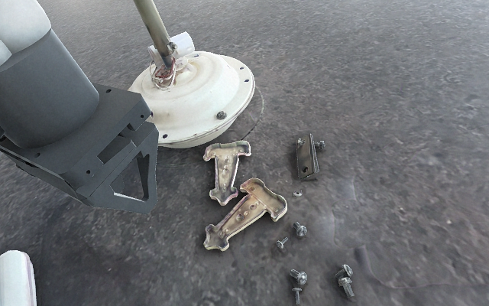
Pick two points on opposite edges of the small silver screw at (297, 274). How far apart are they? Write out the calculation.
Physical size ≈ 1.5 cm
Edge pixels: (292, 269), (305, 282)
Size in pixels = √((305 − 292)² + (282 − 269)²) = 18 px
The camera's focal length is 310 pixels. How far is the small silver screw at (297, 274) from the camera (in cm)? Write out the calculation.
Depth = focal length × physical size ÷ size in pixels = 310 × 1.5 ÷ 18 = 25.8 cm
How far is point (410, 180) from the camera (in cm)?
31.5
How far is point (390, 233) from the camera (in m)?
0.281
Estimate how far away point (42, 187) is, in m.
0.414
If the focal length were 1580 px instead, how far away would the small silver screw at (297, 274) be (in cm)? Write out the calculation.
Depth = focal length × physical size ÷ size in pixels = 1580 × 1.5 ÷ 18 = 131.7 cm
